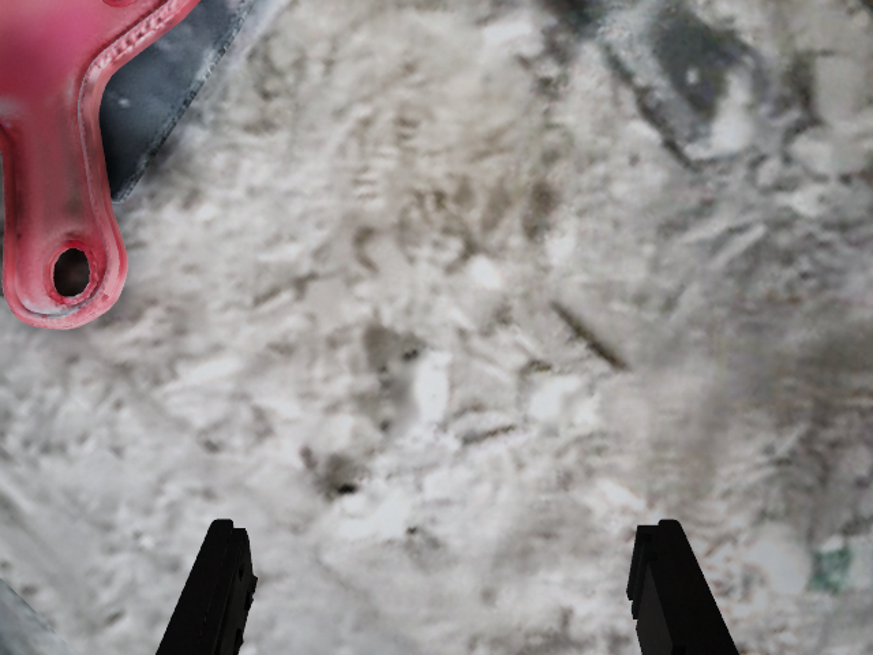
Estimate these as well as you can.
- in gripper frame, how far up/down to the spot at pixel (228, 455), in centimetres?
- 5.4 centimetres down
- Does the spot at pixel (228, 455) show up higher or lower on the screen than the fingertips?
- higher
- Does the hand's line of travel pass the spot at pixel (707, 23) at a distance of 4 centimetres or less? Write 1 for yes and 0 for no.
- 0
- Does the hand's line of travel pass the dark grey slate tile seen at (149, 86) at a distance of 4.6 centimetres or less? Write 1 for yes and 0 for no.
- 0
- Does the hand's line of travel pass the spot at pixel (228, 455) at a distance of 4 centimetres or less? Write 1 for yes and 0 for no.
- 0
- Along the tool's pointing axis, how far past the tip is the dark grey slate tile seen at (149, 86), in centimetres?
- 15.2 centimetres
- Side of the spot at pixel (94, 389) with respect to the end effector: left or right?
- left
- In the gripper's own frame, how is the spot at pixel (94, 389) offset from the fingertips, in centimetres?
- 10.4 centimetres left, 3.5 centimetres down, 10.1 centimetres forward
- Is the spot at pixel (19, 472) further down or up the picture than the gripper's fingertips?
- up
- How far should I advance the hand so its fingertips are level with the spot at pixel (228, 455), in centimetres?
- 9.3 centimetres
